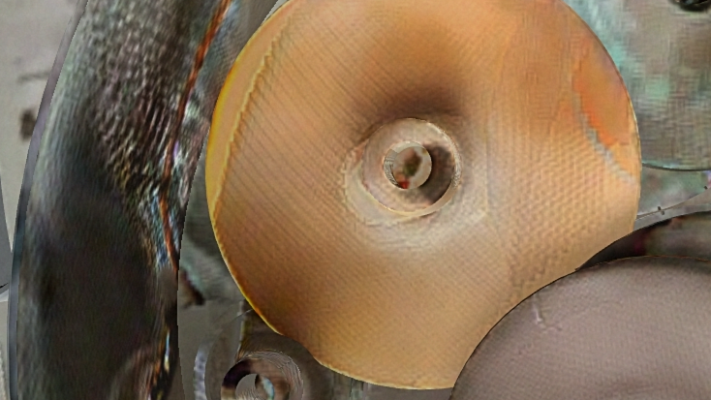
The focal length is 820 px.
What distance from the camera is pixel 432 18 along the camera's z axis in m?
0.198

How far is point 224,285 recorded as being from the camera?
22.2 centimetres

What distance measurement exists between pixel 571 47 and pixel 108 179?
0.109 metres

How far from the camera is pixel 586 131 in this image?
192 millimetres

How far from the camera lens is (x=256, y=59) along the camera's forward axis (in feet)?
0.681

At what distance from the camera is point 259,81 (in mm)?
207

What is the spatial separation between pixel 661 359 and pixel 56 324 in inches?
5.08

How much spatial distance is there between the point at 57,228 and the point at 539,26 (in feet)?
0.381

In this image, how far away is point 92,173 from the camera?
0.529 ft

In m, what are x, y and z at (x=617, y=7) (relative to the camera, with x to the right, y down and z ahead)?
(0.065, -0.048, 0.202)

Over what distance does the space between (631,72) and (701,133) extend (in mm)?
23

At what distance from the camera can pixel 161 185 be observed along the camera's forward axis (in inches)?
7.76

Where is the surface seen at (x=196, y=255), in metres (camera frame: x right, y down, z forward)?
(-0.042, 0.015, 0.221)

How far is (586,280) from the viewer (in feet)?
0.608

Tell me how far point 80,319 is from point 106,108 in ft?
0.133

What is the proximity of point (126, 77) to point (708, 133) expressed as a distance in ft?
0.454

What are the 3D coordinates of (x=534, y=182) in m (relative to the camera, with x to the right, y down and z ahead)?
(0.042, -0.004, 0.192)

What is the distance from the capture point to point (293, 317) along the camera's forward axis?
0.670 ft
